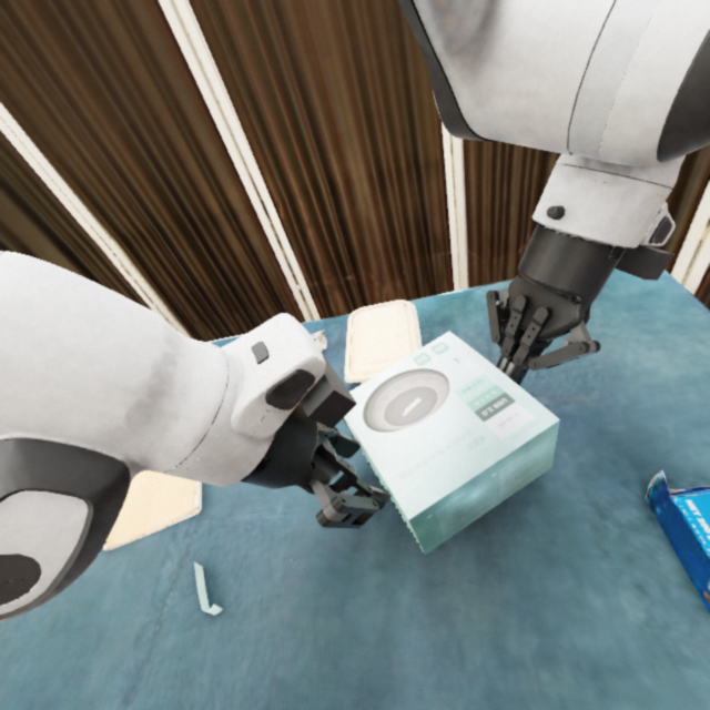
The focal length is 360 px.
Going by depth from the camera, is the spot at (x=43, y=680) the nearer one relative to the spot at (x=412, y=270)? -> yes
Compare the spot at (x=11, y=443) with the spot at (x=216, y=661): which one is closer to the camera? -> the spot at (x=11, y=443)
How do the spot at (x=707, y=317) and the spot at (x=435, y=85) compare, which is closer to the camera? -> the spot at (x=435, y=85)
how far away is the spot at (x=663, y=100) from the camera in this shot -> 177 mm
